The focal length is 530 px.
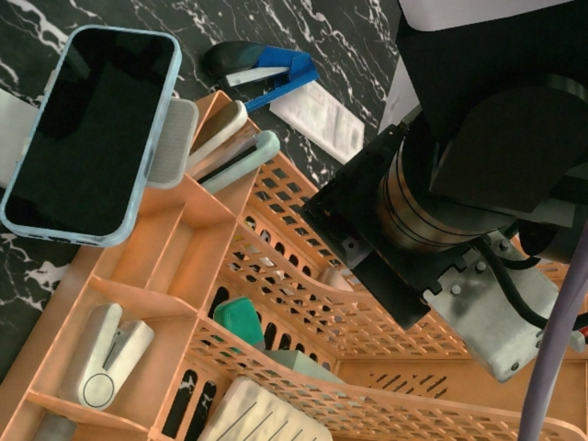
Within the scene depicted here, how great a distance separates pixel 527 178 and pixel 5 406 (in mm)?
318

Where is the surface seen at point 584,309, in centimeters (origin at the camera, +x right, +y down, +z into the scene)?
(25.3, 7.7, 46.6)

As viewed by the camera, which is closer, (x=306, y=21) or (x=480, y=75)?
(x=480, y=75)

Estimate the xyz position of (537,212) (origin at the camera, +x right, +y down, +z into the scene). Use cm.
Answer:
(9.3, -0.3, 20.5)

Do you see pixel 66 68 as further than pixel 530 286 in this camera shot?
Yes

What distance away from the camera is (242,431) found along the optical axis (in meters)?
0.453

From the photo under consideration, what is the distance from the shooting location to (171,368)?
1.139ft

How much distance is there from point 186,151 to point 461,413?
0.266m

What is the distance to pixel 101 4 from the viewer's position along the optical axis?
1.479 feet

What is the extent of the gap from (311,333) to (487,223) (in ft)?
1.226

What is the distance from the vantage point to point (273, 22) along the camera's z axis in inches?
24.60

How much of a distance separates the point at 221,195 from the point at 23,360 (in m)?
0.188

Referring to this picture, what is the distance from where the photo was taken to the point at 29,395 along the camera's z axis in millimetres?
331

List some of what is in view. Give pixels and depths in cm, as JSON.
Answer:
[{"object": "black phone", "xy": [91, 110], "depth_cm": 33.1}, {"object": "blue stapler", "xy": [258, 60], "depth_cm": 54.9}, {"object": "grey phone stand", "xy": [183, 110], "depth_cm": 34.5}]

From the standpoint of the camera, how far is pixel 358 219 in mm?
315

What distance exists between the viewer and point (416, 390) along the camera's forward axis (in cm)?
52.3

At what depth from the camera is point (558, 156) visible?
15.7 centimetres

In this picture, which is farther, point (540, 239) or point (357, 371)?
point (357, 371)
